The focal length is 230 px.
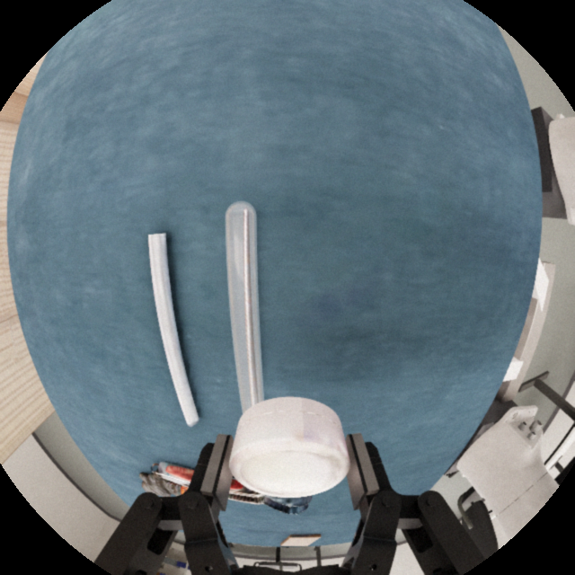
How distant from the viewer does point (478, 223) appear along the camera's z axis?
156 mm

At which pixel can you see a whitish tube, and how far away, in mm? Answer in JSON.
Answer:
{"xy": [184, 392], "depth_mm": 184}

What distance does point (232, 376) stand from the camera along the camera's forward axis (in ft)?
0.63

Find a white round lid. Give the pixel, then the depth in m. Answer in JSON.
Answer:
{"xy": [293, 429], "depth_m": 0.086}

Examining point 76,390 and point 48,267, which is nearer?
point 48,267

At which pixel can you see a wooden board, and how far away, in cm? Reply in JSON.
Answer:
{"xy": [308, 541], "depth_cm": 31.9}

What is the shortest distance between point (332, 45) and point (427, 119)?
0.10 metres

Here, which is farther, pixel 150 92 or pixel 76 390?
pixel 76 390

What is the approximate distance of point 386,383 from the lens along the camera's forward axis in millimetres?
195

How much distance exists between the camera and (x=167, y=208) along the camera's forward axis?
0.515ft

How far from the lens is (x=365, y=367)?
19.0 centimetres

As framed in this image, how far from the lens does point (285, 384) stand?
7.64 inches

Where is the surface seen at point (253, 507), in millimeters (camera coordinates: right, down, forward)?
(-58, 378, 269)

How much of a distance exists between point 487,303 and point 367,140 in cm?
19.4

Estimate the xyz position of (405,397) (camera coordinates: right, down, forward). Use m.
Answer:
(0.122, 0.114, 0.200)

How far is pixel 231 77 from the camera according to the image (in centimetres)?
12.9

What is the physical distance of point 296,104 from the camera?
0.14m

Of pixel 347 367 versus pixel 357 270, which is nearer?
pixel 357 270

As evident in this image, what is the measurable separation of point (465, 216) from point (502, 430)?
36.0 centimetres

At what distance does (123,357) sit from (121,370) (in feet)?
0.07
